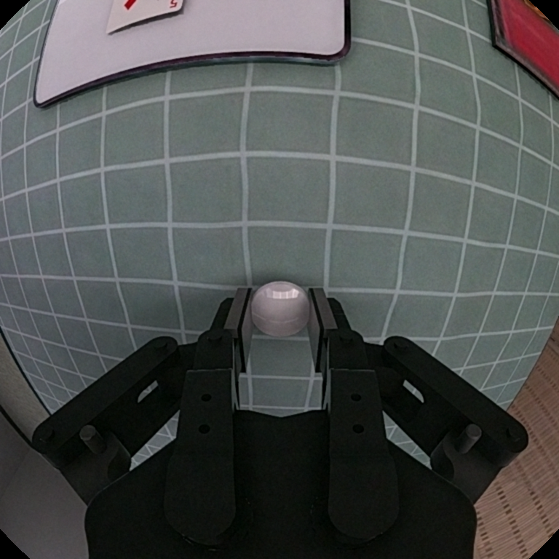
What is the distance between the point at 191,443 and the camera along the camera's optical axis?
42 millimetres

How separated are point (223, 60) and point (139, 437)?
17.2cm

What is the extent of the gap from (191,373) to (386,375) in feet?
0.199

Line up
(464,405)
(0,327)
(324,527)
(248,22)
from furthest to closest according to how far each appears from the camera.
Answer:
(0,327) → (248,22) → (464,405) → (324,527)

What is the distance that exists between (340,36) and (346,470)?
17.4 cm

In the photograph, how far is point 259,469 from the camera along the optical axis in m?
0.043

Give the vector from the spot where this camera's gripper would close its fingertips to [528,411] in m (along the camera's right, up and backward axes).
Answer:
(0.619, -0.314, -0.243)

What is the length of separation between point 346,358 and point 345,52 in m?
0.146

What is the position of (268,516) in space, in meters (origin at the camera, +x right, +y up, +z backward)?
(-0.002, -0.043, -0.033)

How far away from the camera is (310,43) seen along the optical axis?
0.312 ft

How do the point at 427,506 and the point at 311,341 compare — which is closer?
the point at 427,506

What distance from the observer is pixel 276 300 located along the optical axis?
0.116 meters

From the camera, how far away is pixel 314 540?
0.092 feet

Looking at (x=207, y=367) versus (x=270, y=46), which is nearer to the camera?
(x=207, y=367)

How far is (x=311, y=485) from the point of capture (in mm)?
39

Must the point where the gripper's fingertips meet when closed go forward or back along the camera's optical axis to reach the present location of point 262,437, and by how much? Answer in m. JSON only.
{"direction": "back", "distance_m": 0.072}

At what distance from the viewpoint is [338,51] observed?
3.79 inches

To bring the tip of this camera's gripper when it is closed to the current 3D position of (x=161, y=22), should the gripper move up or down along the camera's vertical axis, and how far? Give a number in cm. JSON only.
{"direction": "up", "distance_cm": 16.6}

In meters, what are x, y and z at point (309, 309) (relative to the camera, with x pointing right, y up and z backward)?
(0.014, -0.014, -0.119)

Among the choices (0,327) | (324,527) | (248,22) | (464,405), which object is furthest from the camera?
(0,327)

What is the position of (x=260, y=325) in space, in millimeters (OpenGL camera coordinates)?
(-9, -22, -123)

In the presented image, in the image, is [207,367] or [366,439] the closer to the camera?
[366,439]

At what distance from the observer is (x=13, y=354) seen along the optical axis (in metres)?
0.211

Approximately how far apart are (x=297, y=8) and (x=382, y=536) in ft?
0.665

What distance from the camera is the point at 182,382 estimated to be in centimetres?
7.9

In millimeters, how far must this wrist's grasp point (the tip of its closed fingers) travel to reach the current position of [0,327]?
380
